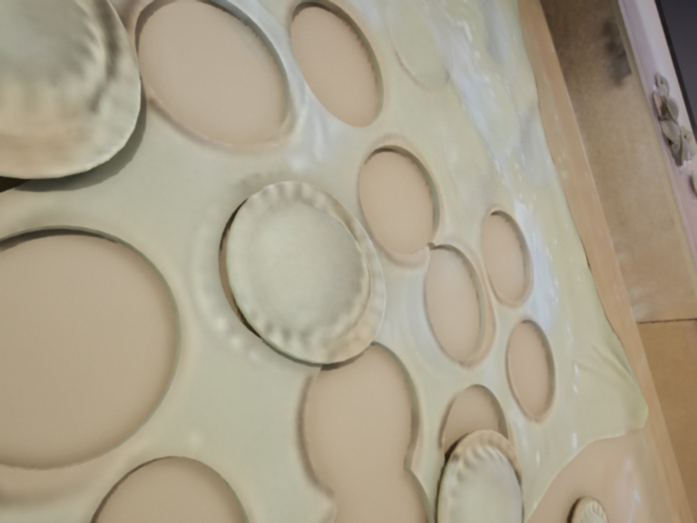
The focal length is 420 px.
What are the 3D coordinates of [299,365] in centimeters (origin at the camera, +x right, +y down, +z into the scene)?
(-1.3, 2.6, 10.7)

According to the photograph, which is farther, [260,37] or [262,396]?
[260,37]

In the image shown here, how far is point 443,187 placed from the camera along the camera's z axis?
16.7 cm

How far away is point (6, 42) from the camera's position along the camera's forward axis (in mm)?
68

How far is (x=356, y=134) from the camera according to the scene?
0.139m

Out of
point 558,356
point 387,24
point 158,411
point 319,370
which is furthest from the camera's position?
point 558,356

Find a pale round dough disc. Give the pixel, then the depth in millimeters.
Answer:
[315, 301], 102 millimeters

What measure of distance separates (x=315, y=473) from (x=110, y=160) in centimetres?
8.6

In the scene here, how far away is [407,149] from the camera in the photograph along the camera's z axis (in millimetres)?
157

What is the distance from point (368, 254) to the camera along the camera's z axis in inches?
4.92

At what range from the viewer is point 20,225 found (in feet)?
0.244

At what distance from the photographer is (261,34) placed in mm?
121

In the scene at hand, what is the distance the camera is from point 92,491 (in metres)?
0.074

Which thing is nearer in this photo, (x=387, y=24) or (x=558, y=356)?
(x=387, y=24)

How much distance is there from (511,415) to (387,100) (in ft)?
0.433

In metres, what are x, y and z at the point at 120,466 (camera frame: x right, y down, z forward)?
(-0.042, 0.038, 0.077)

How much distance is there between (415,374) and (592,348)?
0.156 m

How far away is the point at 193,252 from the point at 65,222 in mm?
25
